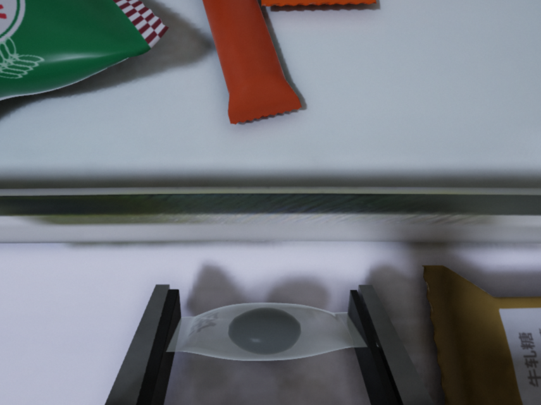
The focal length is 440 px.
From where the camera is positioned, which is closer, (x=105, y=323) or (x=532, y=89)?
(x=105, y=323)

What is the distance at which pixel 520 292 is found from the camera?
0.510 ft

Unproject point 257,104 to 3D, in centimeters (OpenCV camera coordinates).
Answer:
(-0.5, -4.0, 17.8)

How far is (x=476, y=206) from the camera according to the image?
0.433ft

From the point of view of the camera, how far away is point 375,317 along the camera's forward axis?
0.394ft

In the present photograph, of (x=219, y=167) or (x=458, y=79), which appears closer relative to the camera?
(x=219, y=167)

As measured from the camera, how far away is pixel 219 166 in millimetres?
174

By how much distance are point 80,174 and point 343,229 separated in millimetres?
104

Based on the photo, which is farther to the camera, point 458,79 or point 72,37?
point 458,79

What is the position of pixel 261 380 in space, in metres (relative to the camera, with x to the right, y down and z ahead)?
(-0.003, 0.056, 0.140)

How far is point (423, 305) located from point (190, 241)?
0.084 meters

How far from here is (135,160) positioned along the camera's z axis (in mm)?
174

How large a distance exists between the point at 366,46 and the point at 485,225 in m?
0.100

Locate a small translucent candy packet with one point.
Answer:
(216, 331)

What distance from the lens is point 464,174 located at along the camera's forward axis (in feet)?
0.578

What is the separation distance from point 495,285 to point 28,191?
0.502ft

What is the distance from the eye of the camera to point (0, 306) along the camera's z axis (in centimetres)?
14.6

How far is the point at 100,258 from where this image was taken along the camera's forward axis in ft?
0.507
